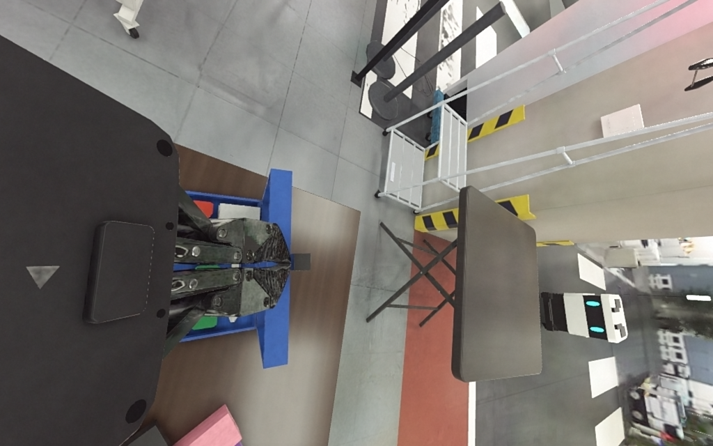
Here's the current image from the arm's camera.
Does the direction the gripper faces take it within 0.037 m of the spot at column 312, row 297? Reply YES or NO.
NO.

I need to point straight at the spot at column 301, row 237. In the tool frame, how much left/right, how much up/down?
Move 0.051 m to the left and 0.036 m up.

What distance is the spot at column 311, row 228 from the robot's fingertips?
Close to 0.184 m.

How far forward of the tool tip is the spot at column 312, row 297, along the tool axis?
Something like 0.174 m.

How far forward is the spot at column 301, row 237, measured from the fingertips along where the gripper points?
Around 0.161 m to go.

